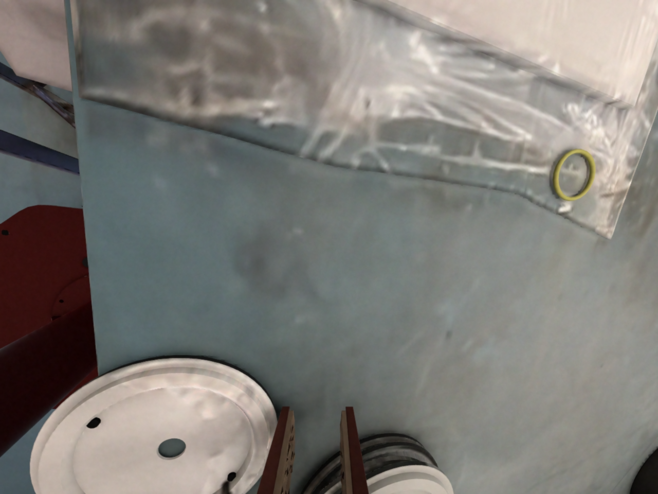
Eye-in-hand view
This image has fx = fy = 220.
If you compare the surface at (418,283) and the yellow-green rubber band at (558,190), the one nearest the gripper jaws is the surface at (418,283).
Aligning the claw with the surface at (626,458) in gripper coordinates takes 33 cm to the right and 16 cm down.
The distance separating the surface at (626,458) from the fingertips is 38 cm.
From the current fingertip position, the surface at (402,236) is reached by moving 4 cm to the right, 9 cm up and 3 cm forward.
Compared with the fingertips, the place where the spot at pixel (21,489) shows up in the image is lower.
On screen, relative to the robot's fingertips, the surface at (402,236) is higher.
